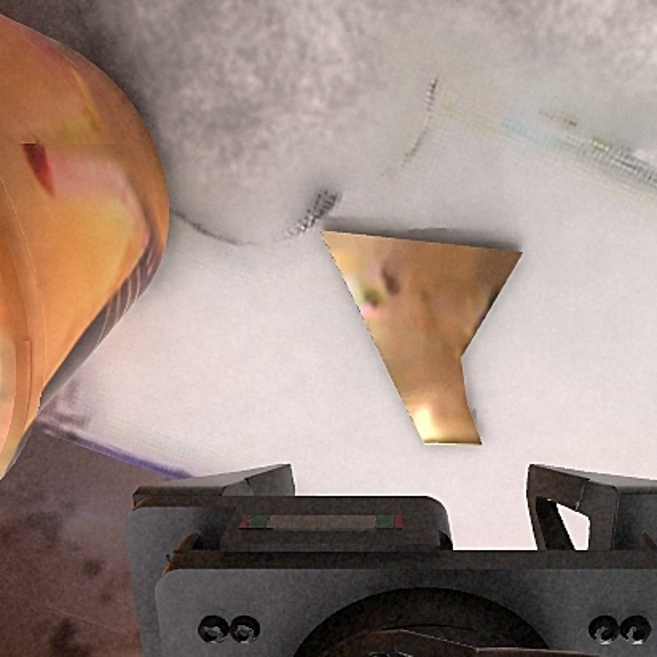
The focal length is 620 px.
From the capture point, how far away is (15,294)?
0.185 meters

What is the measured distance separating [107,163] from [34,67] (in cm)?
4.1

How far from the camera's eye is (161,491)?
0.143m

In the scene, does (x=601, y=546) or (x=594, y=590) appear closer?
(x=594, y=590)

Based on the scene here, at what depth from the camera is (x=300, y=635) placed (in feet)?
0.382

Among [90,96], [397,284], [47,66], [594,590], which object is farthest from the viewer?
[397,284]

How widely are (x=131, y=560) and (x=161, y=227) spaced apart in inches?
9.47

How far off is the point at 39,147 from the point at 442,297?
0.209 m

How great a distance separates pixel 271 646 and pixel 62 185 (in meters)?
0.178

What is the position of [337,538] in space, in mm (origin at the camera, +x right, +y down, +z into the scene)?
(2, 41, 120)

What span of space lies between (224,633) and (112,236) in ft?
0.641

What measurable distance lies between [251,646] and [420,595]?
35 mm

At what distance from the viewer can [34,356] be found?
0.646ft

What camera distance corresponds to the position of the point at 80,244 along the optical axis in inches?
9.44

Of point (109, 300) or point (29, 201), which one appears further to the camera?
point (109, 300)

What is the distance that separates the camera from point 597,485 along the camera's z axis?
5.65 inches

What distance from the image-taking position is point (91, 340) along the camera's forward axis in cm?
27.7

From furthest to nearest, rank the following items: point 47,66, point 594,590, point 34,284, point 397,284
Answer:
1. point 397,284
2. point 47,66
3. point 34,284
4. point 594,590

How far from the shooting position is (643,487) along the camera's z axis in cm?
13.3

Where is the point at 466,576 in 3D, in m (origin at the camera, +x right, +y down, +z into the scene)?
(0.026, 0.046, 0.110)

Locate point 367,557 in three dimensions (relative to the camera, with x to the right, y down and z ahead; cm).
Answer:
(0.8, 4.4, 11.5)

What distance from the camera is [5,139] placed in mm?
204

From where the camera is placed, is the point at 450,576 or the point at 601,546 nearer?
the point at 450,576
